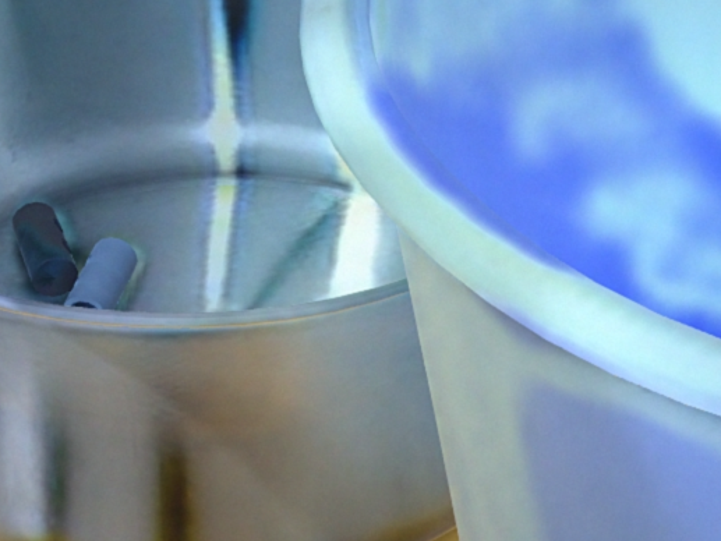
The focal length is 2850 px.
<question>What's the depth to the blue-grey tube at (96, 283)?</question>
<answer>Its depth is about 47.4cm.</answer>
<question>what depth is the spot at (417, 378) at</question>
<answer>About 42.4cm.</answer>
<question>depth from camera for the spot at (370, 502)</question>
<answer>About 42.6cm.</answer>
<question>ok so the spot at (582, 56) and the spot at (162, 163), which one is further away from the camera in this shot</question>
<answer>The spot at (162, 163) is farther.</answer>
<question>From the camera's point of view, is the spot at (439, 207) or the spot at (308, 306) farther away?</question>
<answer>That would be the spot at (308, 306).</answer>
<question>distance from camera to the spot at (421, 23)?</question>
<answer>The depth is 36.7cm.</answer>
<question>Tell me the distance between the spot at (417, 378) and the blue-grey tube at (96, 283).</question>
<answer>Roughly 7.4cm.</answer>
